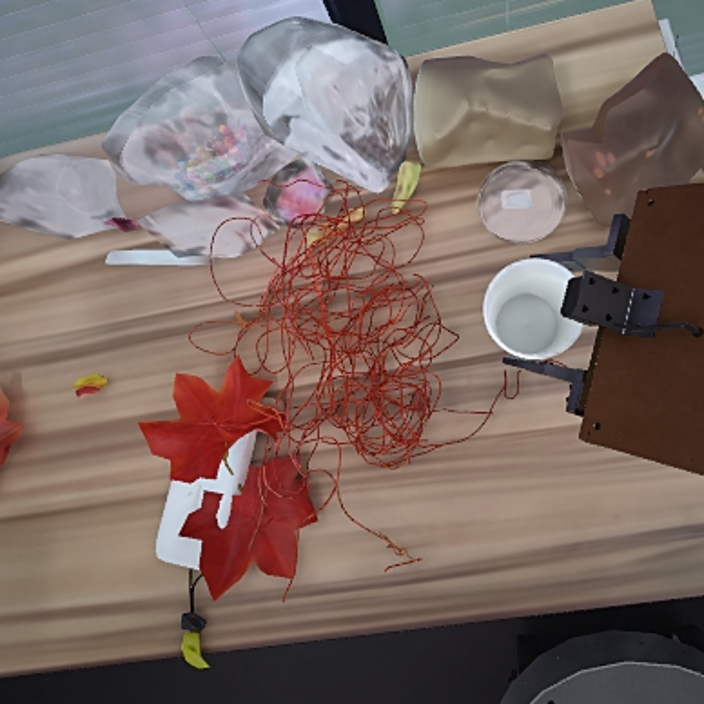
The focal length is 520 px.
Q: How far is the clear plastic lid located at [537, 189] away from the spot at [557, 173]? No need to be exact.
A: 3 cm
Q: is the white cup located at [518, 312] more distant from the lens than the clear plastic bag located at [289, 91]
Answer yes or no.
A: No
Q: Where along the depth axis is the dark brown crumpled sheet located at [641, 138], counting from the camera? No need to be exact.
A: 42 cm
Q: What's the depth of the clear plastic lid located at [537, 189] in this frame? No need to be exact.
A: 51 cm
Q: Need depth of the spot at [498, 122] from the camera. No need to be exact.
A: 49 cm
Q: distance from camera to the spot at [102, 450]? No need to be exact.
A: 61 cm
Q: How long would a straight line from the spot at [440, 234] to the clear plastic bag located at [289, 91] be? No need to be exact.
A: 20 cm
